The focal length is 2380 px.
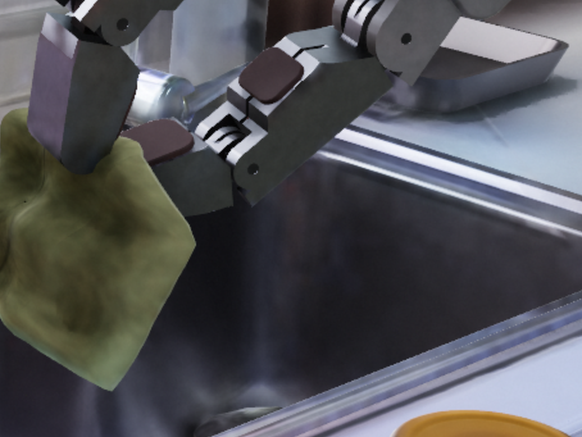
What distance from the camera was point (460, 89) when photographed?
5.596 feet

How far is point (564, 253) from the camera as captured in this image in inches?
58.90

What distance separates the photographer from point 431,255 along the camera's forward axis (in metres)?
1.562

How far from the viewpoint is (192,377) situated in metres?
1.603

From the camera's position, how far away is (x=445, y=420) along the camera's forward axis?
430 mm

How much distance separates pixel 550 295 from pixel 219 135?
59.8 cm

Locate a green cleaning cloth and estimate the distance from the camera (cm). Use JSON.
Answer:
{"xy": [112, 236], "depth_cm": 89.4}

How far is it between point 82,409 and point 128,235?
665 millimetres

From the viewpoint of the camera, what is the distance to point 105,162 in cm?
90.0

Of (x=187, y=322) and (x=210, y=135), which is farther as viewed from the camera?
(x=187, y=322)

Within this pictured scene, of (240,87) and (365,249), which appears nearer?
(240,87)

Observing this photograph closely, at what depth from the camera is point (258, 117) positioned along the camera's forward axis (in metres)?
0.937

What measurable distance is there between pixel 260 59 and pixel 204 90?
1.775ft

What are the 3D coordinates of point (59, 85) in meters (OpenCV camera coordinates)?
(-0.086, -0.050, 0.891)

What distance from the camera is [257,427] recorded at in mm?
1151

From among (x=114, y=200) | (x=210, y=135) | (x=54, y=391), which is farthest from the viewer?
(x=54, y=391)

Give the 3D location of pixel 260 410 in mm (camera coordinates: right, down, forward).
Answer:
(-21, 131, 1629)
